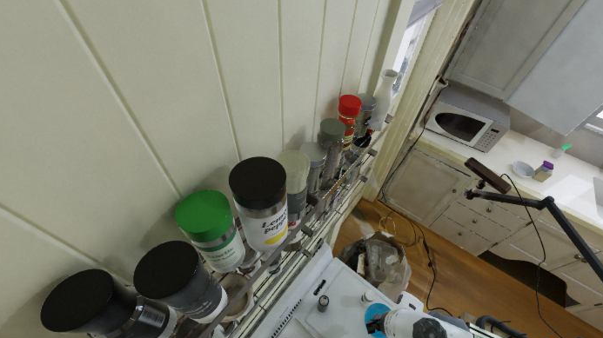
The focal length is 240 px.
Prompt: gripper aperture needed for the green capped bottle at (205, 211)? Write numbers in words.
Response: five centimetres

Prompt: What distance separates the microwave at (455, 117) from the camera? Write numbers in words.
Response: one hundred sixty-eight centimetres

